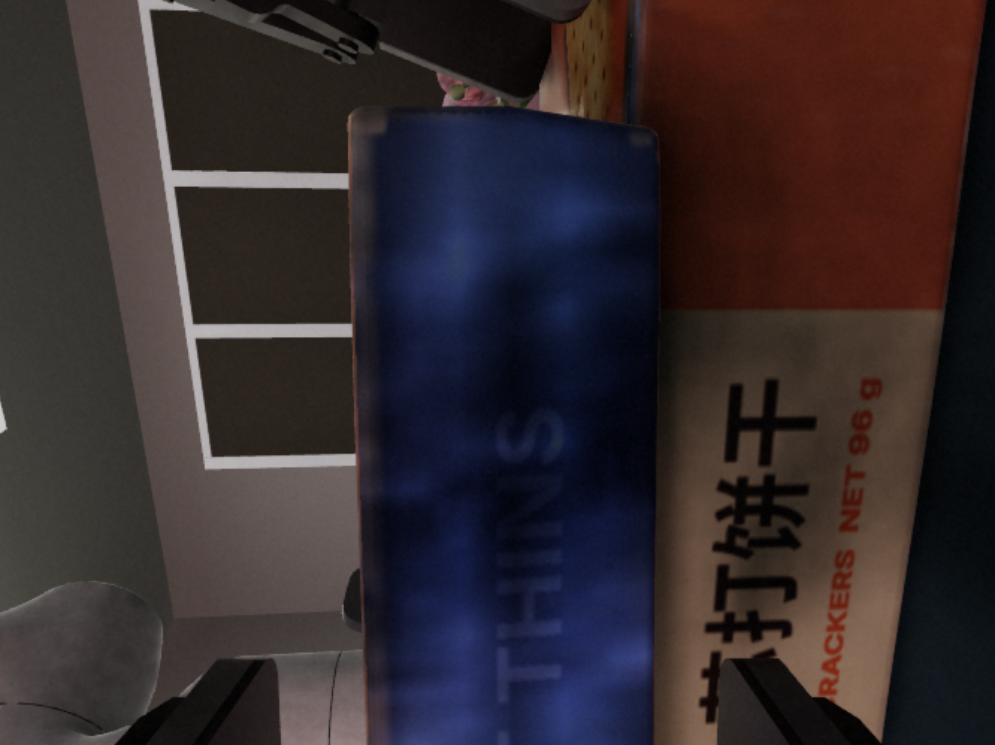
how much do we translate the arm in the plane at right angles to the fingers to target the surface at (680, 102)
right: 2.6 cm, up: 8.7 cm
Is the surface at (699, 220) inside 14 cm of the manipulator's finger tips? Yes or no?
yes
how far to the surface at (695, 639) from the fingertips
~4.1 cm
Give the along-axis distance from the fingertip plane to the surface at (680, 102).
~1.4 cm
